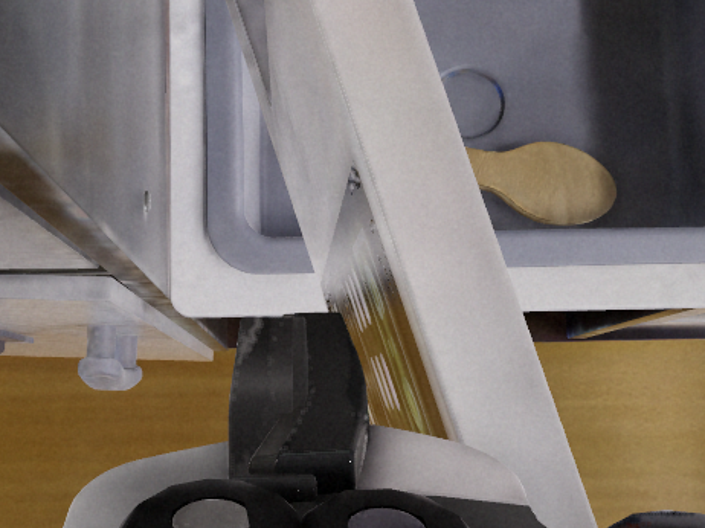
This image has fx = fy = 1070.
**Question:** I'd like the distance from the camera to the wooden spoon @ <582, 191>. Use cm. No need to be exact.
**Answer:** 53

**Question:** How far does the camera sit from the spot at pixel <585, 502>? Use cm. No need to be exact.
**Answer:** 10

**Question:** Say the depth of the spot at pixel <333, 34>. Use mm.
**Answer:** 102

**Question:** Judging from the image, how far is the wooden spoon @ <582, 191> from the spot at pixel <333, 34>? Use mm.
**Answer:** 444

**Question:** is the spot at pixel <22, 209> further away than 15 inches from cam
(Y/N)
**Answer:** N.

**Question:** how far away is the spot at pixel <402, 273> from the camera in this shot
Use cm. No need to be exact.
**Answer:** 10

